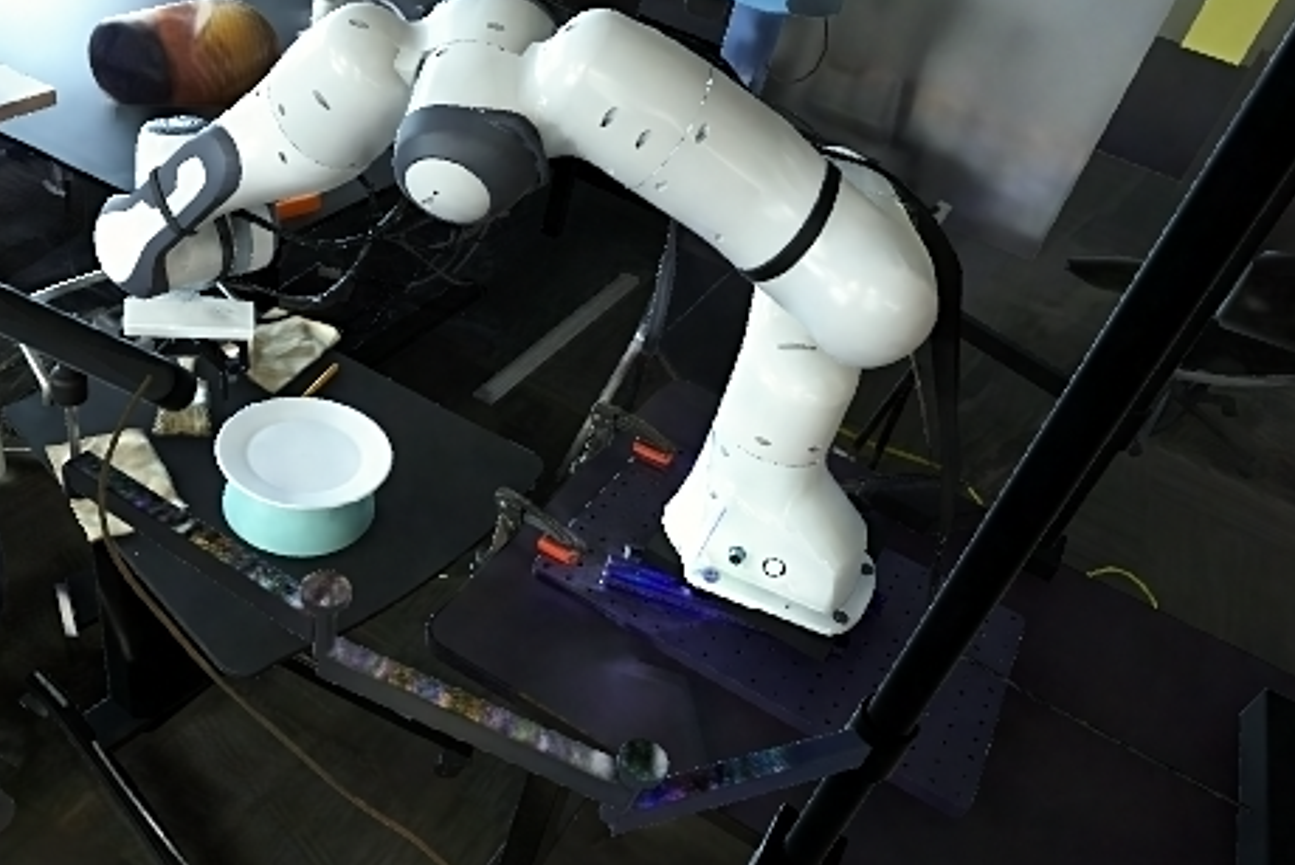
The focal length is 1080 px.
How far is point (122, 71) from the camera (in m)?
2.203
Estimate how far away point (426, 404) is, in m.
1.455
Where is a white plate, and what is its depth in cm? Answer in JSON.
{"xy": [330, 449], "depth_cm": 123.4}
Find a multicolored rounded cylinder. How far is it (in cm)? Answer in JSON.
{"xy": [133, 57], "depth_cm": 220.0}
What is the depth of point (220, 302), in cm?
118.9
